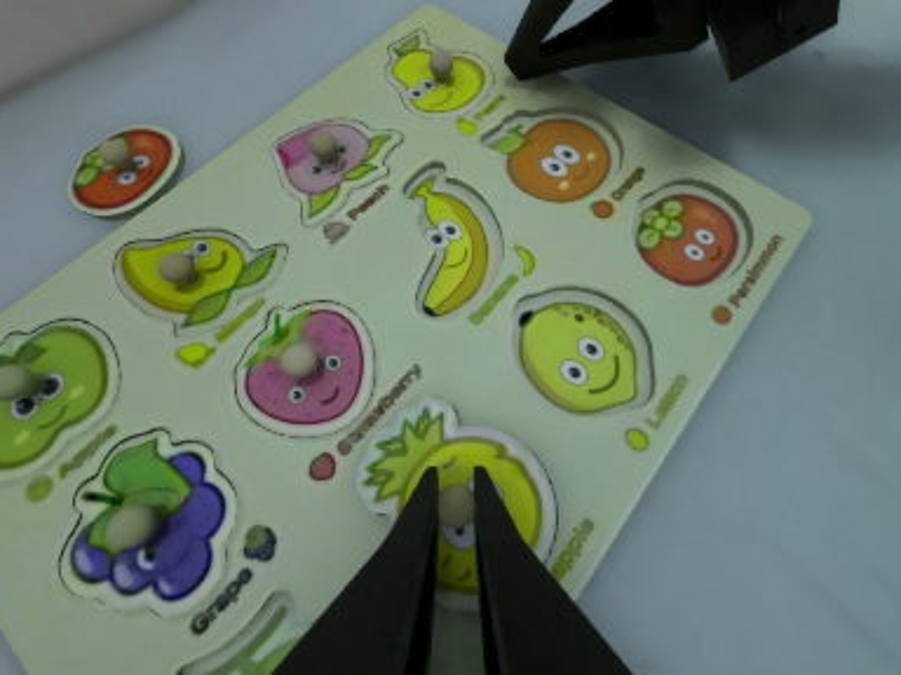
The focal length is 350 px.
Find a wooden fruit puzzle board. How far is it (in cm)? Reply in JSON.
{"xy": [592, 209], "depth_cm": 15.1}
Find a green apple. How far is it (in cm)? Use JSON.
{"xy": [62, 359], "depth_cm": 13.0}
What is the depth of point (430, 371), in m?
0.128
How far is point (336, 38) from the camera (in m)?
0.198
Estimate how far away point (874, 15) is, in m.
0.203
